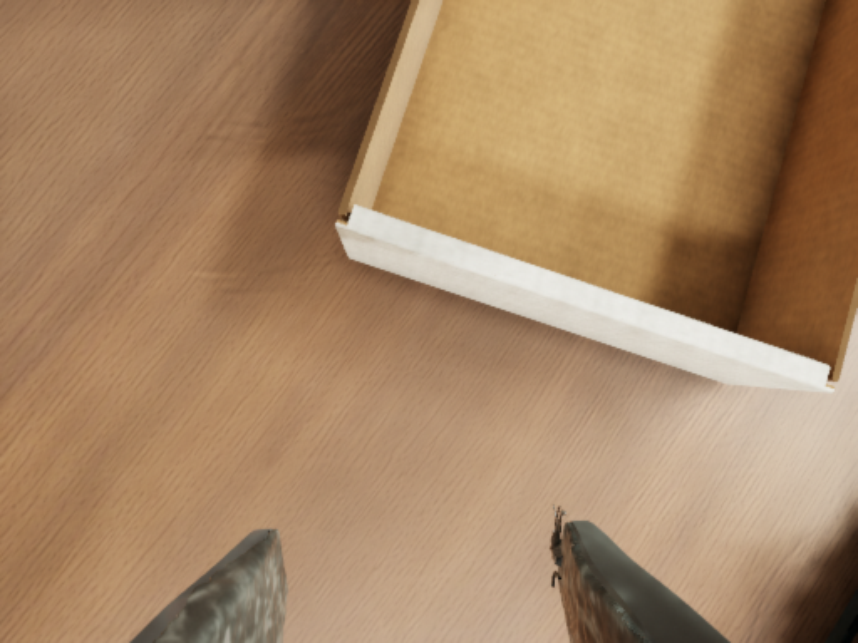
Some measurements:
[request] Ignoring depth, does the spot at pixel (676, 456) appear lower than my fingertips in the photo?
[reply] no
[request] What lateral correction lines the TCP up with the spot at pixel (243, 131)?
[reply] 7.6 cm to the left
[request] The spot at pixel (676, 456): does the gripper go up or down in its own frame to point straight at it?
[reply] down
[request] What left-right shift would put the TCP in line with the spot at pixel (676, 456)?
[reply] 10.8 cm to the right
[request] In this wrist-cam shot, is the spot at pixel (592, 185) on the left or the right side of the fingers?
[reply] right
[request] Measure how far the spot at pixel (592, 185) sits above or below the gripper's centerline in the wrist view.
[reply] 3.8 cm up
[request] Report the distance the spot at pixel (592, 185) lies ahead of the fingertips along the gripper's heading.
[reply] ~17.0 cm
